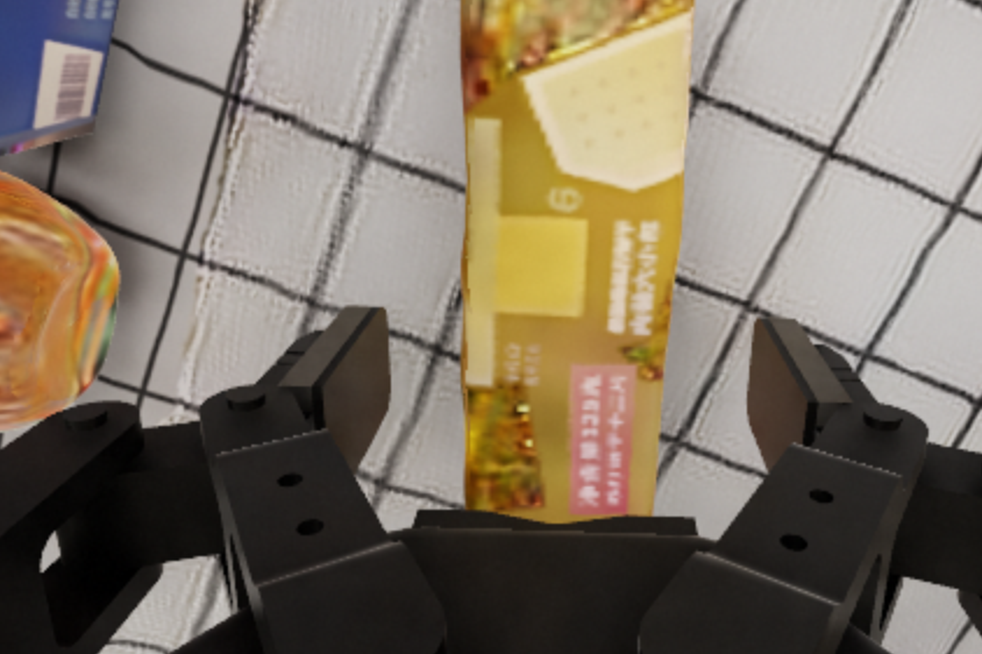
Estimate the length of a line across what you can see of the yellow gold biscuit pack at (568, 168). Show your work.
True size ≈ 4.4 cm
Opposite edges: (465, 168), (684, 168)
Size in pixels = 684 − 465 = 219 px
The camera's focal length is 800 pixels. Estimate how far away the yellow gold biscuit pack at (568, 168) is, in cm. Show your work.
Depth = focal length × true size ÷ size in pixels = 800 × 4.4 ÷ 219 = 16.1 cm
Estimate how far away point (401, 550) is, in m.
0.07
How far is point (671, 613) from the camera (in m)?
0.06
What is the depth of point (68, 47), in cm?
18.8
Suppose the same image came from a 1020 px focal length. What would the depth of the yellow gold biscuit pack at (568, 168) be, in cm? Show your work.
Depth = focal length × true size ÷ size in pixels = 1020 × 4.4 ÷ 219 = 20.5 cm
